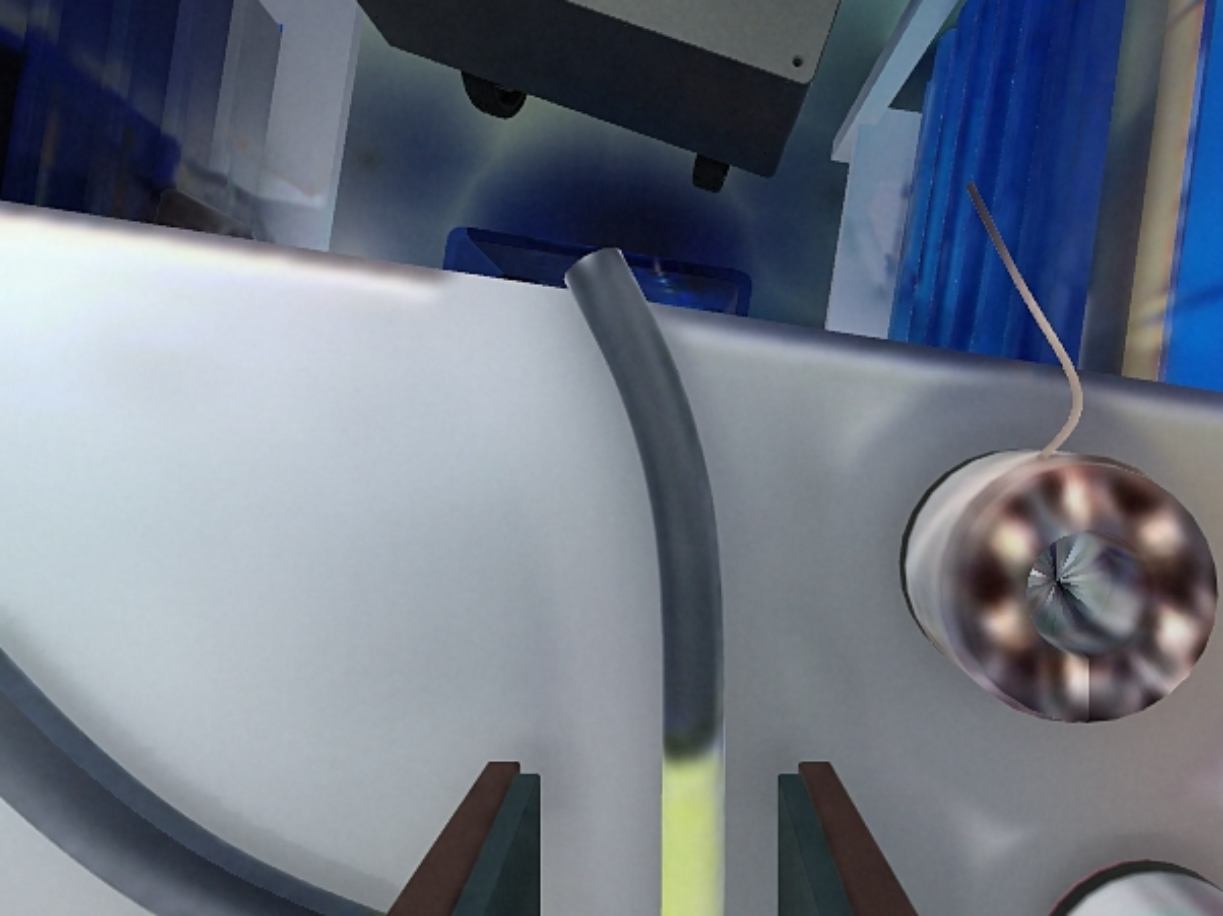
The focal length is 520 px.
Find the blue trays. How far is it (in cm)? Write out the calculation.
Position in the image: (131, 187)
Endpoints: (103, 73), (168, 82)
Size in pixels = √((168 − 103)² + (82 − 73)²) = 66 px
Physical size ≈ 7.2 cm
Depth = focal length × physical size ÷ size in pixels = 520 × 7.2 ÷ 66 = 56.7 cm
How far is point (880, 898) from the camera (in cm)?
4.9
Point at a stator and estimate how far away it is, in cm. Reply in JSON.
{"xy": [1049, 604], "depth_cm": 7.2}
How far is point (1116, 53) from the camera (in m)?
0.51
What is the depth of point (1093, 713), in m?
0.07
